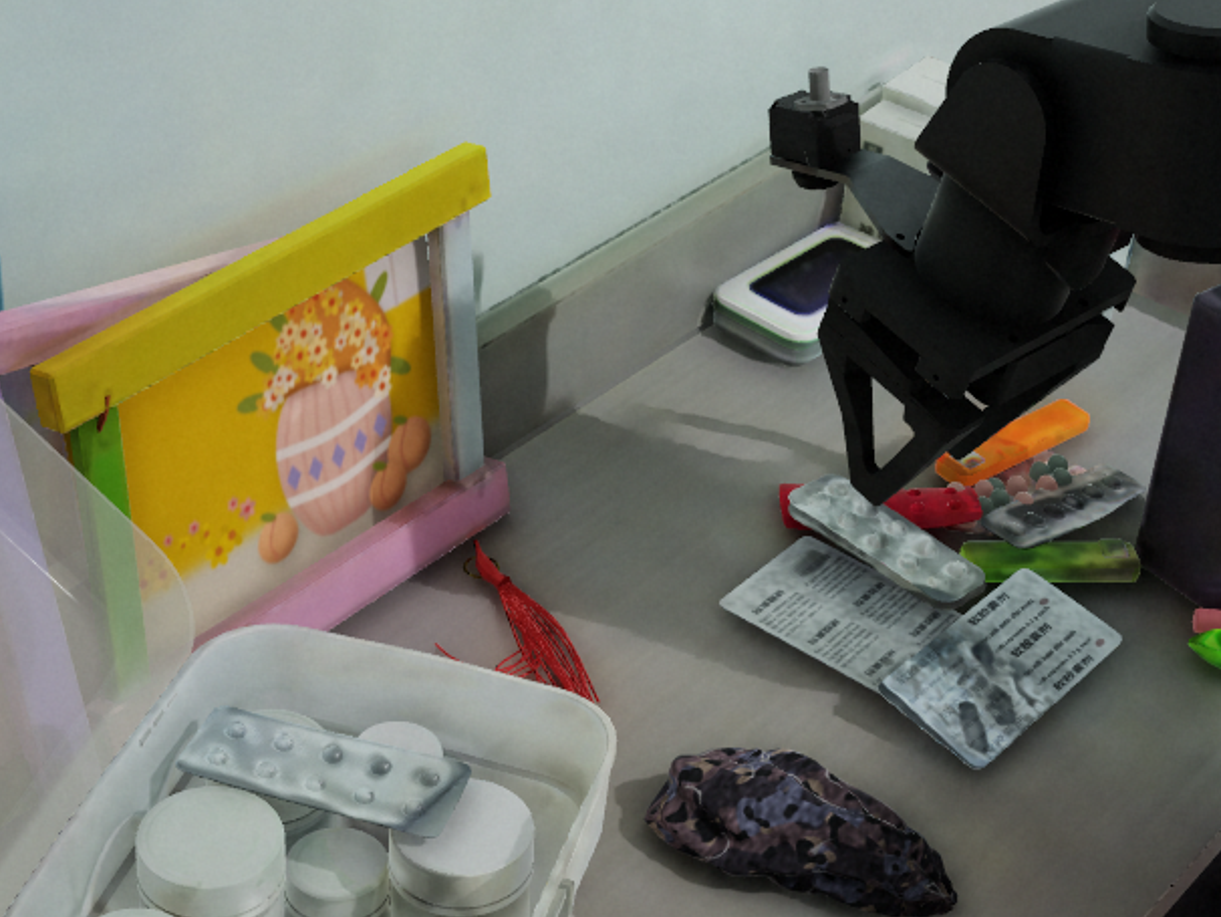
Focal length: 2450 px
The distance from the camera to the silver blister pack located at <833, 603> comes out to 37.1 inches.
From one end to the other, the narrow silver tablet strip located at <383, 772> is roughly 3.3 inches.
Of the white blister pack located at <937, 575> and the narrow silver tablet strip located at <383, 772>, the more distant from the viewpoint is the white blister pack.
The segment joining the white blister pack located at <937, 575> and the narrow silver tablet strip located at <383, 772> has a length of 11.3 inches.
